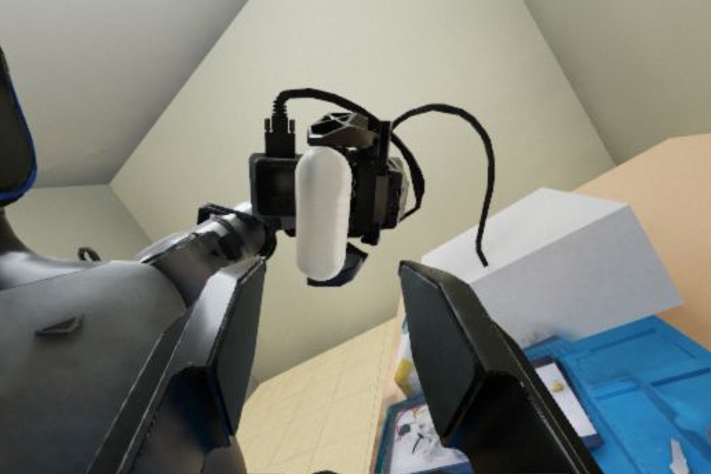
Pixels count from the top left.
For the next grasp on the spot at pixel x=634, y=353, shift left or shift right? right
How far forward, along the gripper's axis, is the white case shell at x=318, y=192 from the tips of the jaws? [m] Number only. 0.034
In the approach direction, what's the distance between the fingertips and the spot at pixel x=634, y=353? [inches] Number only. 3.4
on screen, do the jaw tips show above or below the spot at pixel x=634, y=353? above
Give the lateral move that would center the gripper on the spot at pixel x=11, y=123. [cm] left by 21.2
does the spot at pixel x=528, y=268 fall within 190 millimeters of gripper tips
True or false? false
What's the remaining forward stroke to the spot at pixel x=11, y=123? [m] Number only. 0.147
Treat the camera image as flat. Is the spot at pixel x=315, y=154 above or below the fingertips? above
